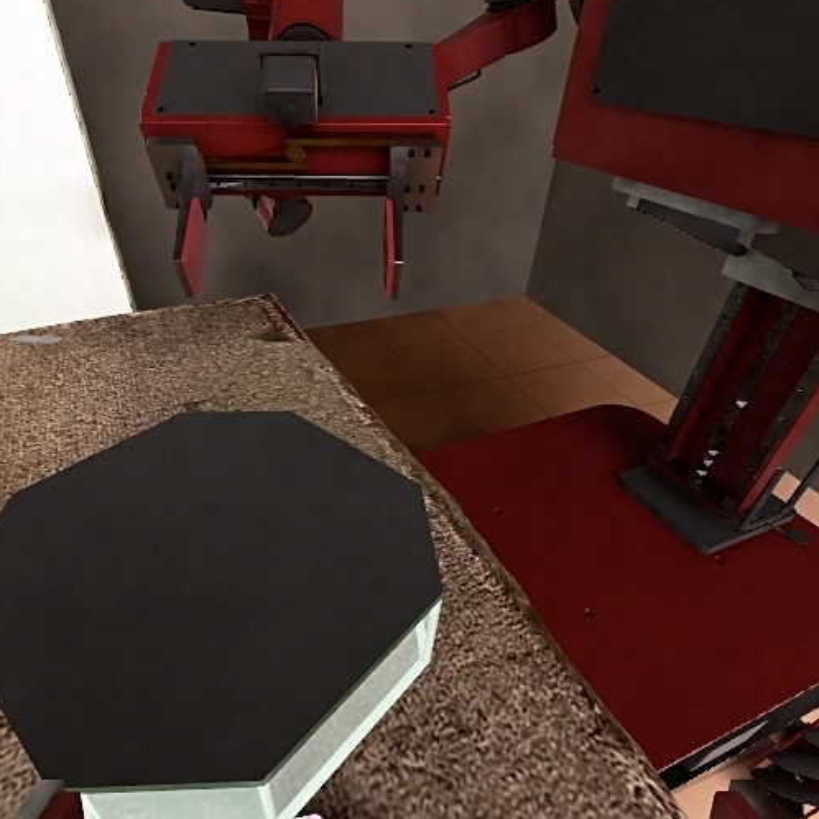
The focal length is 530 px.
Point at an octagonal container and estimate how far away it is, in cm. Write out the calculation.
Pixel: (115, 615)
Endpoints: (16, 735), (424, 497)
Size in the image = sqrt((424 - 16)^2 + (735 - 497)^2) = 472 px
Real size ≈ 13.4 cm
Distance from the camera = focal length * real size / size in the image = 530 * 13.4 / 472 = 15.0 cm
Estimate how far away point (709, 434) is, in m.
0.772
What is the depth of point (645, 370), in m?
1.762
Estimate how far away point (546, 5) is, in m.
0.650
